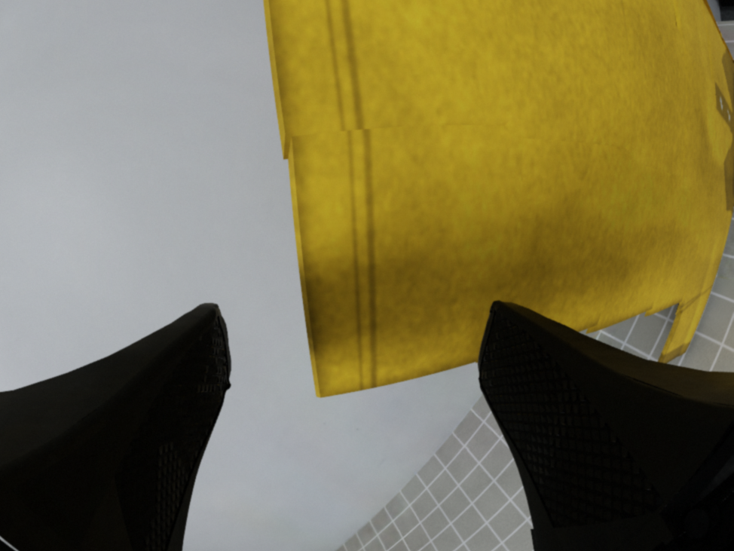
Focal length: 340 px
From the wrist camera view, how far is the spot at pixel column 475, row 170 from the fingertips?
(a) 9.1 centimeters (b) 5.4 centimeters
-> (b)
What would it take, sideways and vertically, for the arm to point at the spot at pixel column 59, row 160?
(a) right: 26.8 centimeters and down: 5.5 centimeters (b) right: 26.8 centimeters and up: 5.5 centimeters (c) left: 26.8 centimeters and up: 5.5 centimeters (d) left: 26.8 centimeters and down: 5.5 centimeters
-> (c)
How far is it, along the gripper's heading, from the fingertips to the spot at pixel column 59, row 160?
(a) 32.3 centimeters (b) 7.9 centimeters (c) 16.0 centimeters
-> (c)
